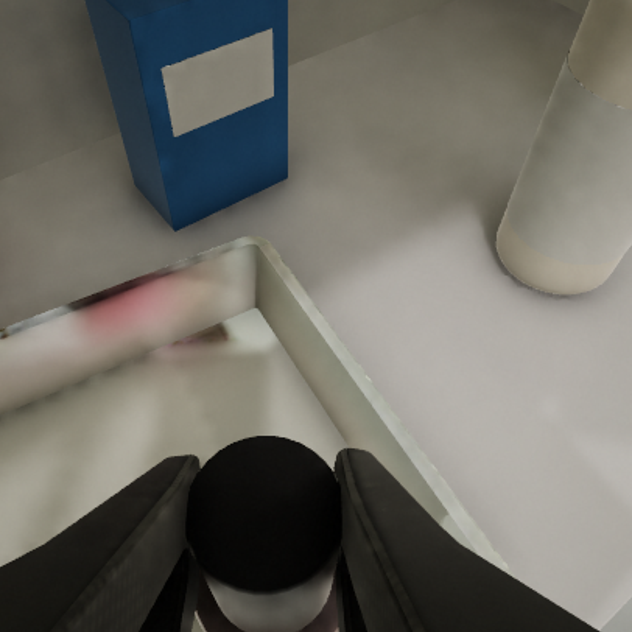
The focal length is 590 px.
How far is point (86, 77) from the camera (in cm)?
28.0
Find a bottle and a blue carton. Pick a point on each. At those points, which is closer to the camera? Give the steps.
Bottle: at (274, 511), depth ≈ 7.9 cm
Blue carton: at (179, 83), depth ≈ 21.7 cm
Compare the depths: 7.9 < 21.7
Answer: bottle
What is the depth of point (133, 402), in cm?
21.4
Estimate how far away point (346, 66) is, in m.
0.349
